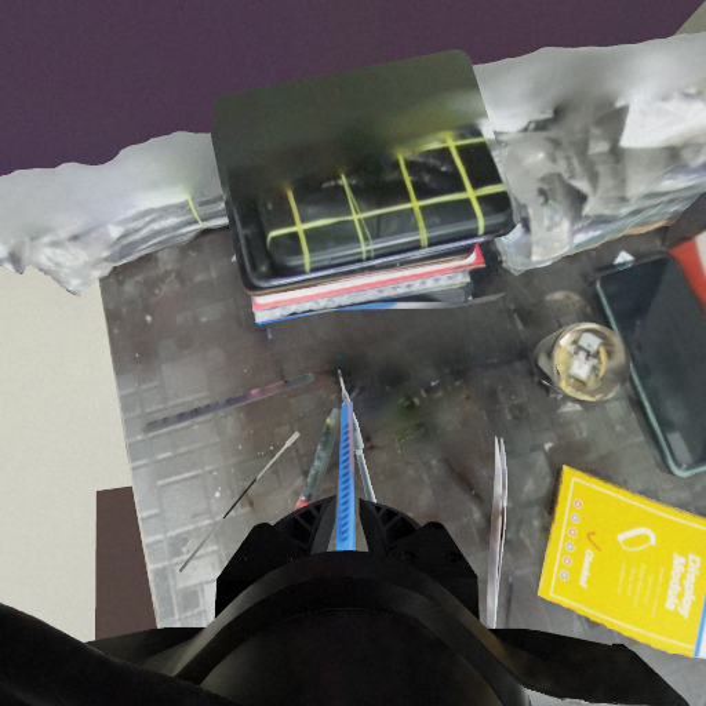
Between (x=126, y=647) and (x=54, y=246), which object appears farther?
(x=54, y=246)

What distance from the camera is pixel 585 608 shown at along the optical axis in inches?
7.23

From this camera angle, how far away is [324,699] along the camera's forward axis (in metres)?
0.034

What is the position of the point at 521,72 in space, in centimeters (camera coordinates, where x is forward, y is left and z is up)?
(16.9, -11.2, 18.5)

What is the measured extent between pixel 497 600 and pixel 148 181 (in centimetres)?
39.5

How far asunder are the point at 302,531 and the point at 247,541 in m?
0.031

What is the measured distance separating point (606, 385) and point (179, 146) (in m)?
0.352

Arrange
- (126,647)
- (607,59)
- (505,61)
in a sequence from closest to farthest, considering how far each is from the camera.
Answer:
(126,647) < (607,59) < (505,61)

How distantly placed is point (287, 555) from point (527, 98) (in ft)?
0.956

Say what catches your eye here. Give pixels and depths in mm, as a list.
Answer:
- yellow pack (621, 548): 186 mm
- silver screwdriver (366, 480): 193 mm
- thin pen (206, 408): 200 mm
- small round container (594, 348): 196 mm
- black marker pen (321, 454): 191 mm
- steel tweezers (499, 519): 188 mm

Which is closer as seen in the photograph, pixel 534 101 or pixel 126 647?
pixel 126 647

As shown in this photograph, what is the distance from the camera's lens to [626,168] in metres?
0.164

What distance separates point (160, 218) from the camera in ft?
0.645

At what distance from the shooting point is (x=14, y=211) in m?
0.172

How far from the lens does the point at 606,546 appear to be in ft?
0.615

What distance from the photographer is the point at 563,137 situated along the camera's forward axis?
0.570 ft

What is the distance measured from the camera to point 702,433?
198mm

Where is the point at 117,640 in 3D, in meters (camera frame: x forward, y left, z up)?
(0.066, 0.060, -0.074)
